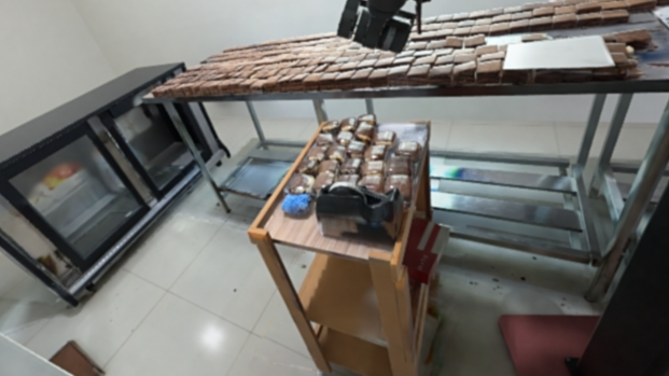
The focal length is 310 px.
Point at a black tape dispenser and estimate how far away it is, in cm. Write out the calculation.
Location: (346, 213)
Endpoints: (315, 204), (402, 218)
Apparent span = √((402 - 315)² + (218 - 204)²) = 88 px
Actual span ≈ 18.4 cm
Distance = focal length · actual span / apparent span = 310 · 18.4 / 88 = 64.8 cm
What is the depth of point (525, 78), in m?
0.751
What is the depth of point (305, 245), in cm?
69.5
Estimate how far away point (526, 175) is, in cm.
137.1
